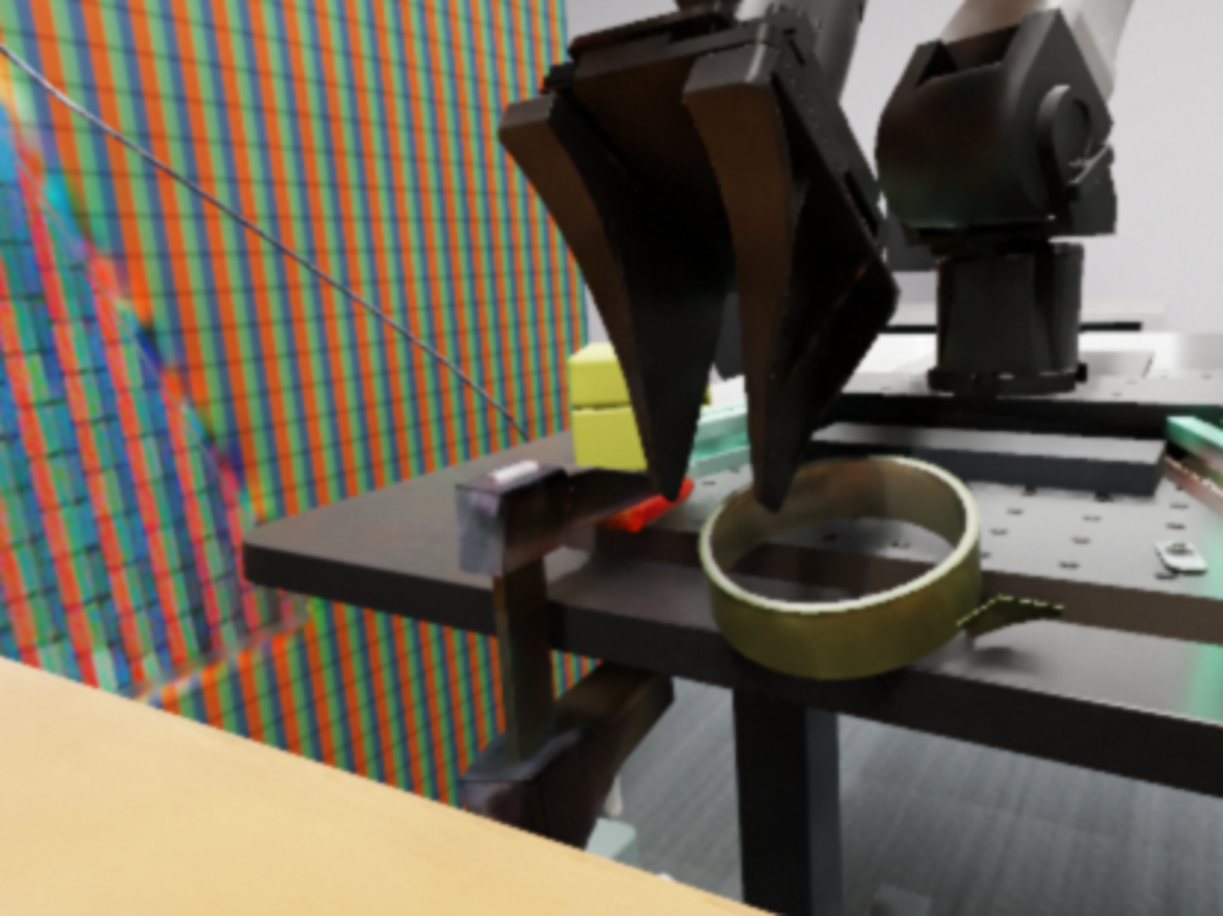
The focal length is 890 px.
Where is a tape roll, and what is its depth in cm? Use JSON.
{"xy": [816, 486], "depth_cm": 29.8}
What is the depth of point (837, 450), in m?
0.384
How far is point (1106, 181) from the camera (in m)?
0.363
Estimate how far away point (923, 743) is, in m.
1.749
